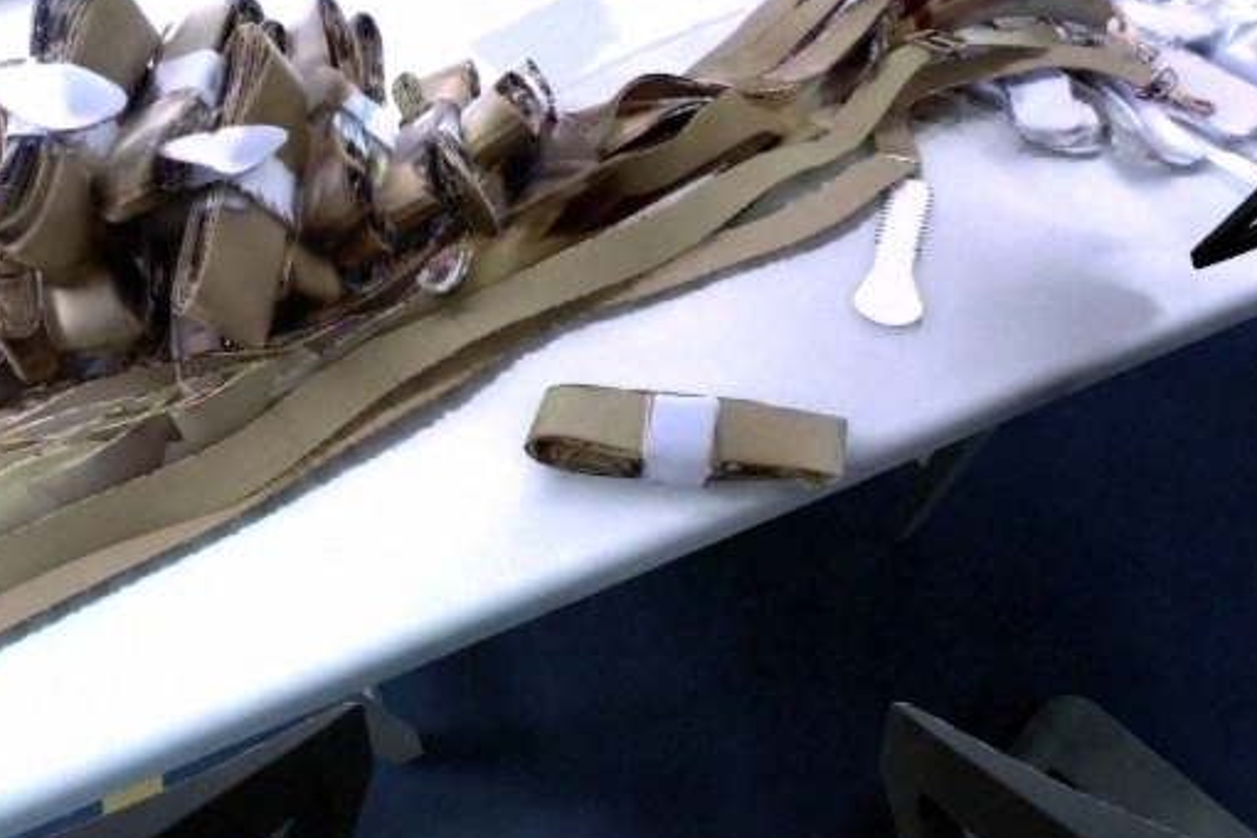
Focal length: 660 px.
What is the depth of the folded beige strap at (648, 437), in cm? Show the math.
Actual size ≈ 19.0 cm
Opposite edges: (529, 426), (844, 455)
Size in pixels = √((844 - 529)² + (455 - 426)²) = 316 px
Distance from the camera = focal length · actual size / size in pixels = 660 · 19.0 / 316 = 39.7 cm
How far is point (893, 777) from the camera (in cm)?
11.0
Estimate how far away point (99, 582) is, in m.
0.373
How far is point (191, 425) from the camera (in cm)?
39.5
